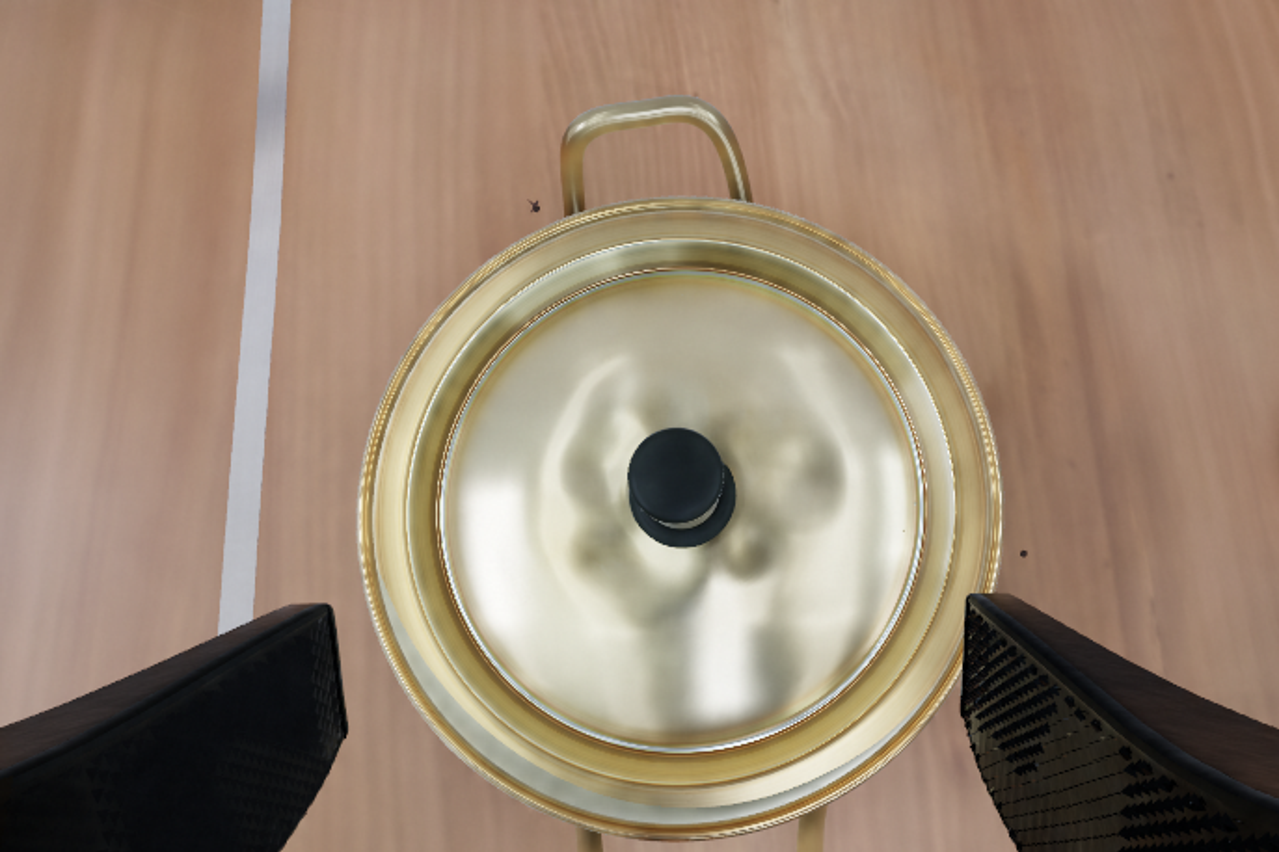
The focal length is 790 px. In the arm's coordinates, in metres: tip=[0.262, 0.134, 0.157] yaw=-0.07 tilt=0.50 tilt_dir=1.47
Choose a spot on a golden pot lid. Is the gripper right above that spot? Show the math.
Golden pot lid: at (766, 518)
Where the gripper would land: (683, 638)
Offset right in the picture ≈ 0.021 m
Offset up in the picture ≈ 0.030 m
Picture right, in the arm's axes = (cos(yaw), sin(yaw)) = (cos(-0.07), sin(-0.07)) = (0.998, -0.070)
Picture up, in the arm's axes = (-sin(yaw), cos(yaw)) = (0.070, 0.998)
Move = offset right × picture right + offset up × picture up = 0.021 × (0.998, -0.070) + 0.030 × (0.070, 0.998) = (0.023, 0.028) m
New position = tip + move = (0.262, 0.134) + (0.023, 0.028) = (0.285, 0.162) m
Length of the move = √(0.023² + 0.028²) = 0.036 m
Lined up (within 0.02 m)? 0.036 ≥ 0.02, so no
